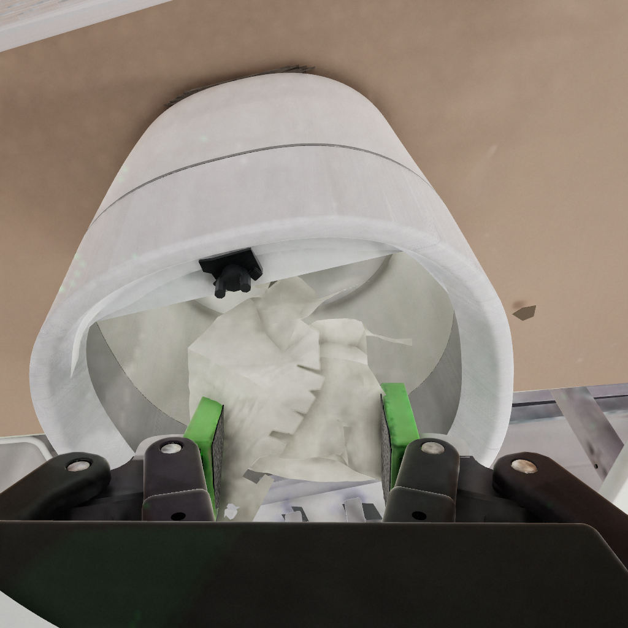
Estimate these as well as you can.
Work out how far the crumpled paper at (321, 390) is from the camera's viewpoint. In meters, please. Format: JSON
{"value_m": 0.149}
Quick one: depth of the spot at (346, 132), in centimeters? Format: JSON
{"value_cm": 16.4}
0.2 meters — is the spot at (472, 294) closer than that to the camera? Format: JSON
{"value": true}
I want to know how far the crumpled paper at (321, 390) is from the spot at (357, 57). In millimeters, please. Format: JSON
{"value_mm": 152}
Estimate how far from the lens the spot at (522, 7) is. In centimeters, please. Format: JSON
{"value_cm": 22.2}
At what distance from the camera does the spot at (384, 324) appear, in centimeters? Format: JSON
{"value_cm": 26.7}
